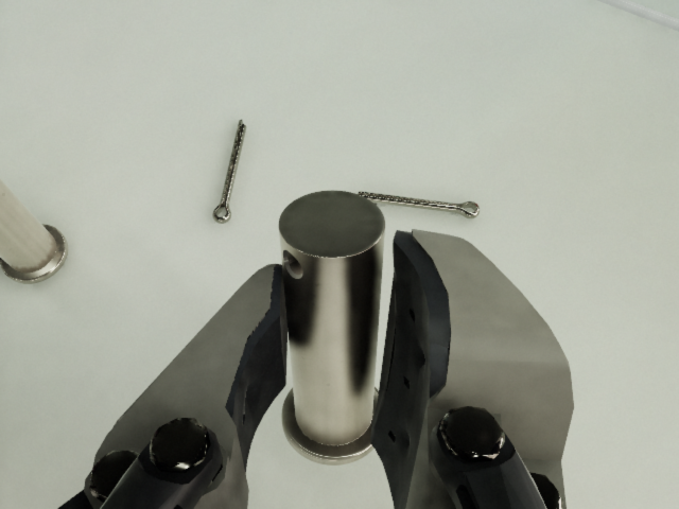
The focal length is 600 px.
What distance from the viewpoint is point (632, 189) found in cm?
25.9

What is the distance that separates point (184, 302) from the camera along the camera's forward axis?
0.236 m

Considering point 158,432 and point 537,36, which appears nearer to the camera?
point 158,432

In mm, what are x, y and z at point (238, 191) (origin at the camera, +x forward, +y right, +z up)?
(259, -44, 27)

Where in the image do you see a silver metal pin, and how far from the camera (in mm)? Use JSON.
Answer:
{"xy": [331, 326], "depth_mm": 113}

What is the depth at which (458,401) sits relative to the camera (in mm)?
81

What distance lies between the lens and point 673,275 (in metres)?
0.240

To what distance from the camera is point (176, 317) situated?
23.3 cm

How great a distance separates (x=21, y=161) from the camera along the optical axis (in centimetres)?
26.7

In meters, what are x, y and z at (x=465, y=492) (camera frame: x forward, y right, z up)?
(0.071, 0.015, -0.028)

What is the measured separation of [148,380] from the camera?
222mm

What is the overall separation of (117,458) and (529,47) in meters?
0.280

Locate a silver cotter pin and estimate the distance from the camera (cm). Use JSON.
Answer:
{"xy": [238, 150], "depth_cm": 26.5}

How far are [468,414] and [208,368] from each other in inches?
1.72

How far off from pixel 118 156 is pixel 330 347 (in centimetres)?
19.0

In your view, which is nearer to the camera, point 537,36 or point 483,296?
point 483,296

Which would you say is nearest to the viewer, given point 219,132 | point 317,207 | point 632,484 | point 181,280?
point 317,207

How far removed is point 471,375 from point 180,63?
0.848 feet

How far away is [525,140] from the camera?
0.889 ft
